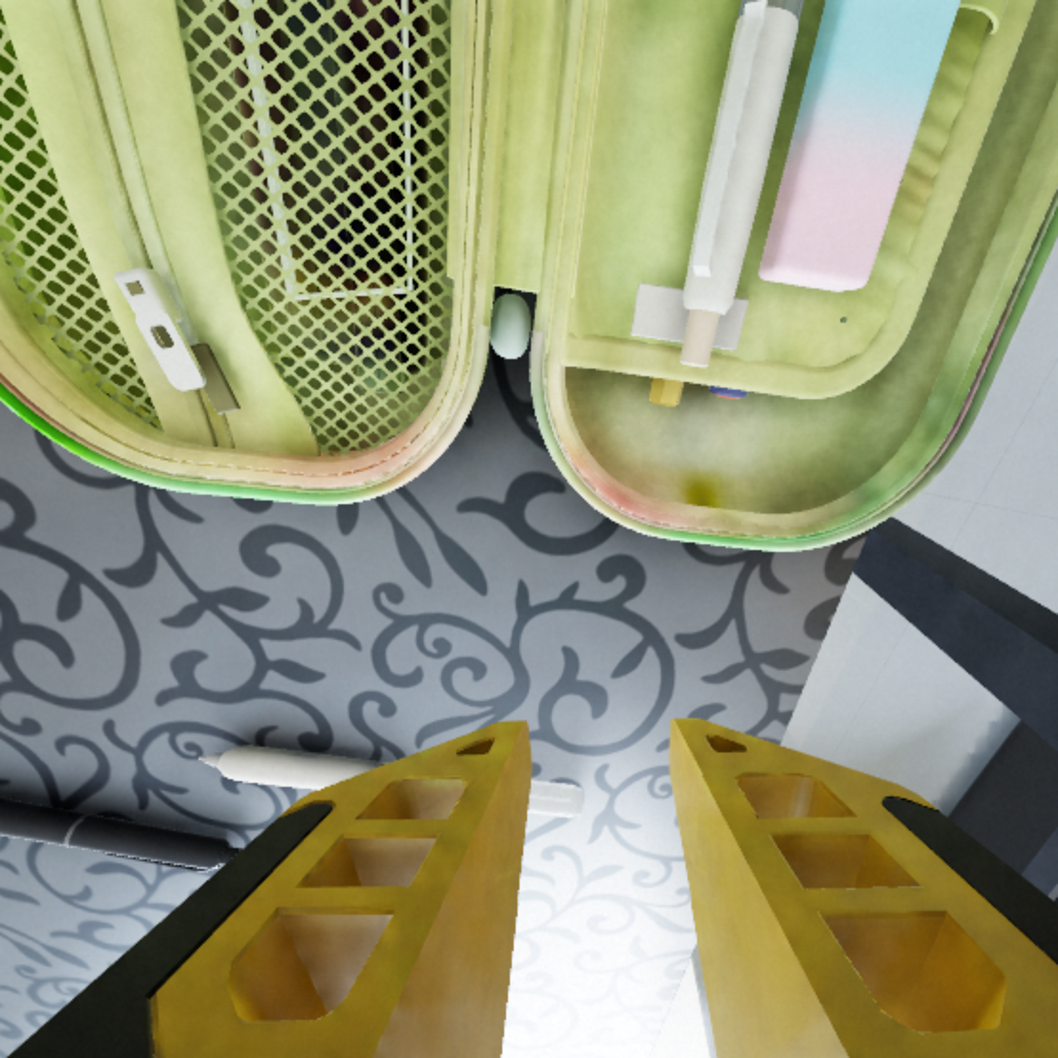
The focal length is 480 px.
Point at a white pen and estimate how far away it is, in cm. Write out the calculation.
Position in the image: (707, 279)
Edge pixels: (704, 173), (761, 186)
Size in pixels = sqrt((761 - 704)^2 + (186 - 173)^2) = 58 px
Real size: about 1.1 cm
Distance from the camera = focal length * real size / size in pixels = 480 * 1.1 / 58 = 9.1 cm
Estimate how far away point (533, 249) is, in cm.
9.5
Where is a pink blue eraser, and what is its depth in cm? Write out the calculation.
Position in the image: (858, 63)
Edge pixels: (796, 123), (910, 152)
Size in pixels = sqrt((910 - 796)^2 + (152 - 123)^2) = 118 px
Real size: about 2.1 cm
Distance from the camera = focal length * real size / size in pixels = 480 * 2.1 / 118 = 8.5 cm
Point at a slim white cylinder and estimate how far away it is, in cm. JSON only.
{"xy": [308, 764], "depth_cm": 17.3}
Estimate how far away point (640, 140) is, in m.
0.095
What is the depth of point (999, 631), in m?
0.275
